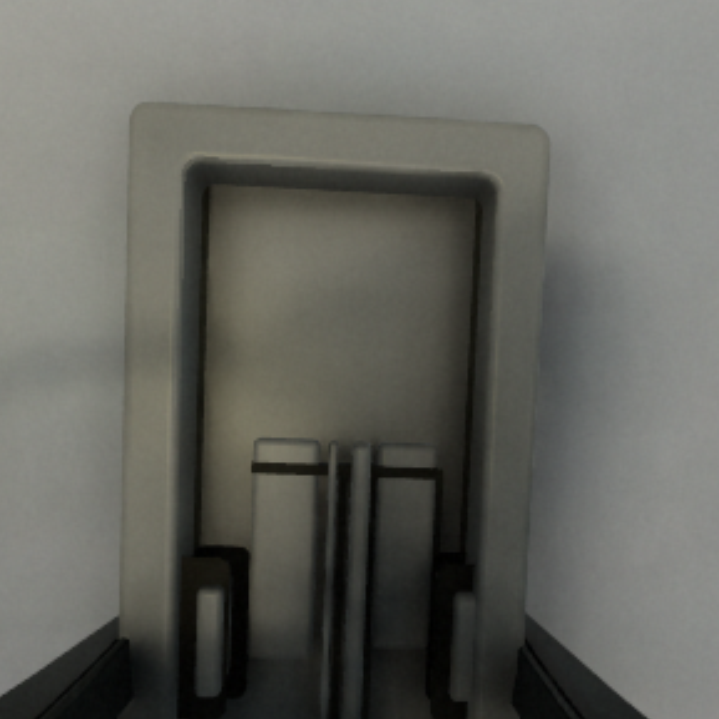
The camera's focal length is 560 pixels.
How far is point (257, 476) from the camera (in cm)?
8.4
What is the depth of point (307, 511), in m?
0.085
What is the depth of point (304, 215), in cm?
8.5
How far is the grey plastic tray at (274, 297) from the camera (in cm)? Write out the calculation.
Physical span ≈ 5.7 cm
Edges: (119, 611), (524, 620)
Apparent span = √((524 − 119)² + (620 − 611)²) = 405 px
Depth = focal length × physical span / apparent span = 560 × 5.7 / 405 = 7.9 cm
